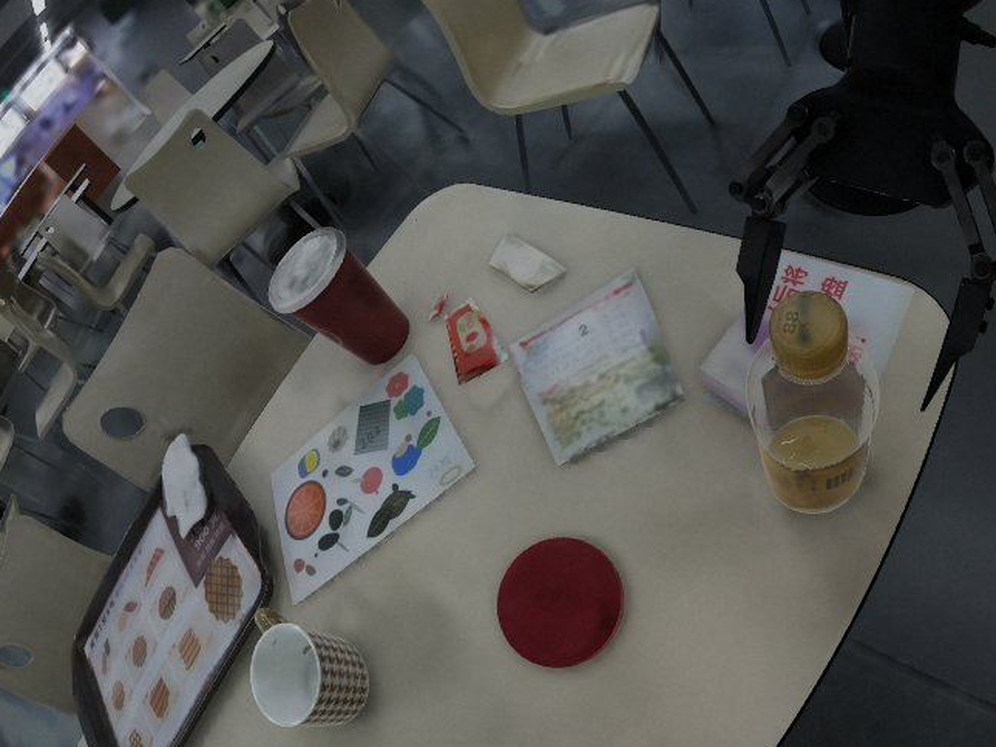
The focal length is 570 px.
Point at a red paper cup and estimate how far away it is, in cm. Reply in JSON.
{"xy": [369, 335], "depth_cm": 50.0}
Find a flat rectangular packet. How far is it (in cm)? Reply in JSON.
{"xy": [599, 361], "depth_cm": 43.2}
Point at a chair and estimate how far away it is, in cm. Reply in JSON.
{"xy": [603, 60], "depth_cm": 129.5}
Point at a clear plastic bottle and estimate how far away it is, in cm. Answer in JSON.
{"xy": [816, 429], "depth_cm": 20.7}
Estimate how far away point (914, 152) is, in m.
0.19
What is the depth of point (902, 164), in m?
0.20
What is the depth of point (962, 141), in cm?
17.7
